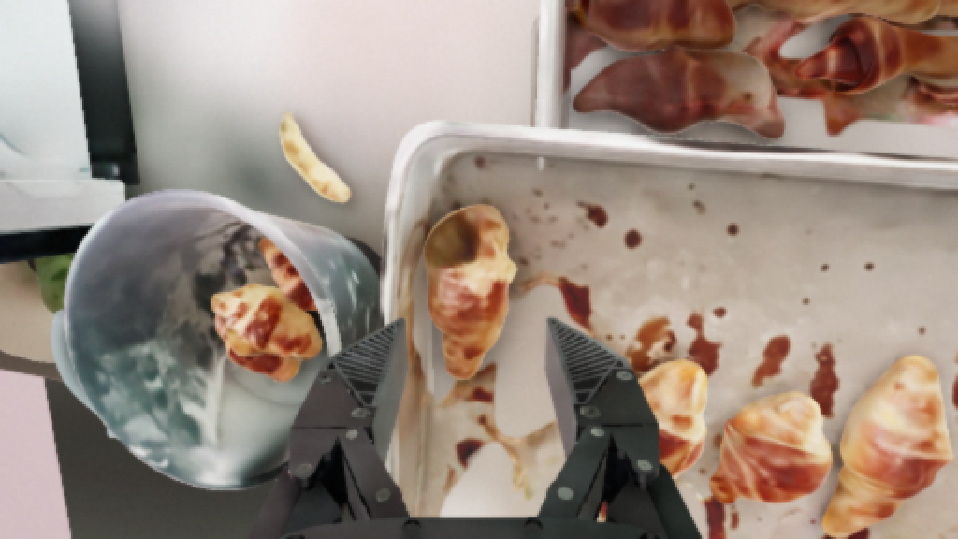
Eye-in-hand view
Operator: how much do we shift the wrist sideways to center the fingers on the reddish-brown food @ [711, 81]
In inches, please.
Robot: right: 5.1
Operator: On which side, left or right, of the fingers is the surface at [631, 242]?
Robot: right
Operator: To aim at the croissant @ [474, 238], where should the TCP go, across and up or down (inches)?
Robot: left: 0.0, up: 1.4
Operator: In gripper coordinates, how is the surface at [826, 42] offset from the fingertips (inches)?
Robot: right: 7.9, up: 5.2, forward: 4.3
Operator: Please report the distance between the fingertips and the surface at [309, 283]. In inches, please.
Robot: 6.0
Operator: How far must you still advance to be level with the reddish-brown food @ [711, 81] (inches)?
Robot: 3.6
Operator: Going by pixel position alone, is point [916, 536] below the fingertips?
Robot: yes
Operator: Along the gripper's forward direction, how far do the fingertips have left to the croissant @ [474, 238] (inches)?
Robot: 1.5
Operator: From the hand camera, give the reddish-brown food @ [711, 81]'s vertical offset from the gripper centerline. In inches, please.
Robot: up: 4.3
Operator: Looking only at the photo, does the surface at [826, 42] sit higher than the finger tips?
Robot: yes
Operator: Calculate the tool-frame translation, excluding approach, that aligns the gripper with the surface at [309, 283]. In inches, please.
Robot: left: 4.4, down: 0.6
